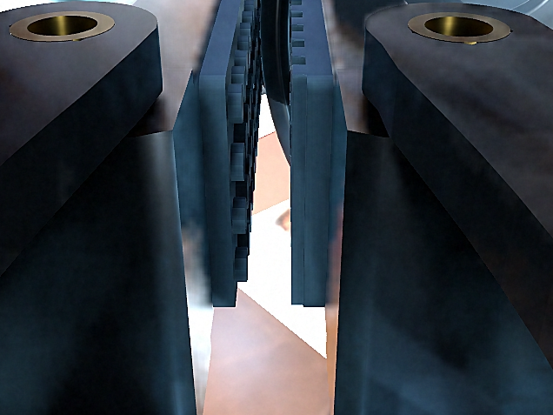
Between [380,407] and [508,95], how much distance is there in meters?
0.026

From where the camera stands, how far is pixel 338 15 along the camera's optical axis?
64 millimetres

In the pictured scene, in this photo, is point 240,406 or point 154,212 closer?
point 154,212

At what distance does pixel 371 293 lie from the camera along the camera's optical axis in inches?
1.79

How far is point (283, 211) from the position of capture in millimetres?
258

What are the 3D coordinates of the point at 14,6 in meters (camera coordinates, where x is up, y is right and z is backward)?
(0.057, -0.075, -0.206)

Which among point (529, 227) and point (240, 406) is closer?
point (529, 227)

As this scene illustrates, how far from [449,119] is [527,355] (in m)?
0.024

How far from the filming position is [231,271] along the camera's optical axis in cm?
6.2

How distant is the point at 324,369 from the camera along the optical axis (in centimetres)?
30.6

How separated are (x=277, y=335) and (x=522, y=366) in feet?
0.811

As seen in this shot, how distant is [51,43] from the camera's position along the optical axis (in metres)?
0.040

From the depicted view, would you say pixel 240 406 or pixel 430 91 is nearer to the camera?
pixel 430 91

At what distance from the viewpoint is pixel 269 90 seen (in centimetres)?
10.3

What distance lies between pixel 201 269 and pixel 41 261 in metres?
0.014

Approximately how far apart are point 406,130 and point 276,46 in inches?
2.59

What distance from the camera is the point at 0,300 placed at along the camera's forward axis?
46 millimetres

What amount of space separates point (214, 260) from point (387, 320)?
0.063 ft

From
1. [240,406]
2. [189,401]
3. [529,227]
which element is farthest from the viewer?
[240,406]

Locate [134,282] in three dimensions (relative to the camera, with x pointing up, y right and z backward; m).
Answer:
(-0.005, -0.009, -0.045)

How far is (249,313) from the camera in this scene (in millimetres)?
283

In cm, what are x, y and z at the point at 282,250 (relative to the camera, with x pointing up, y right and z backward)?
(-1.6, 0.2, -26.7)

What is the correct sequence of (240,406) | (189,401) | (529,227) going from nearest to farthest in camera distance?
(529,227) < (189,401) < (240,406)
